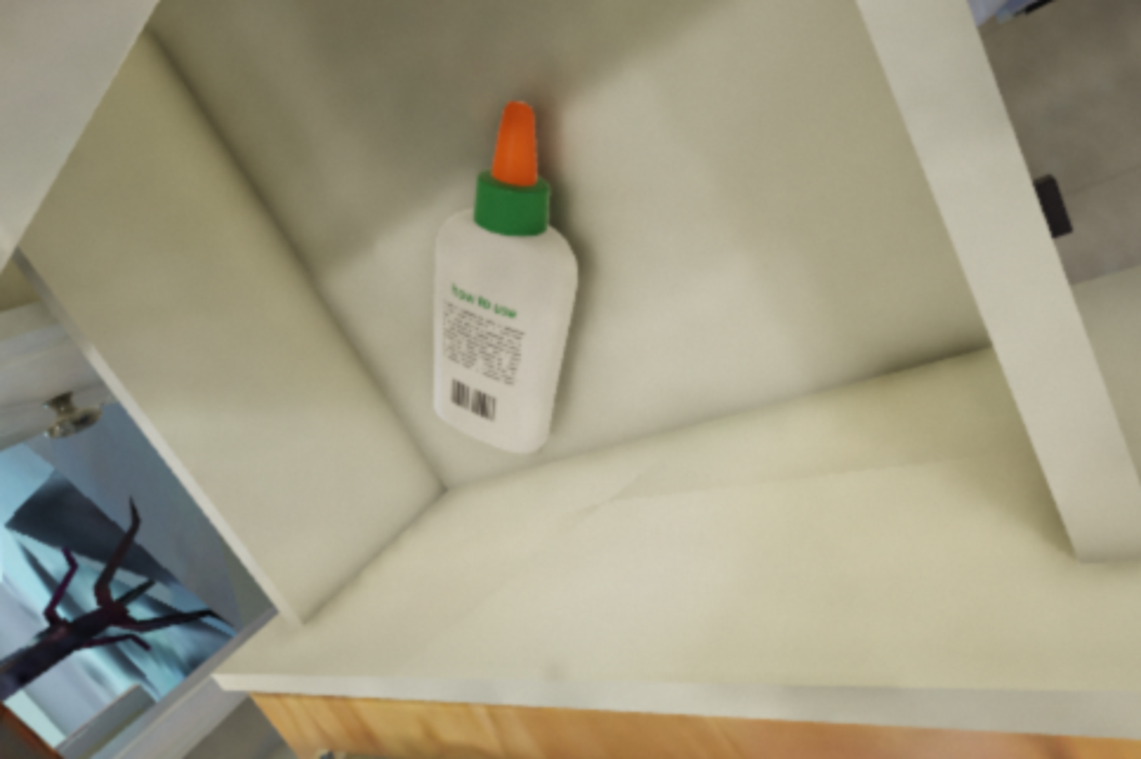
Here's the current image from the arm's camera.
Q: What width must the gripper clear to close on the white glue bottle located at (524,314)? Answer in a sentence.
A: I'd estimate 5.7 centimetres.
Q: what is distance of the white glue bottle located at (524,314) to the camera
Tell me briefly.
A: About 22.6 centimetres from the camera.
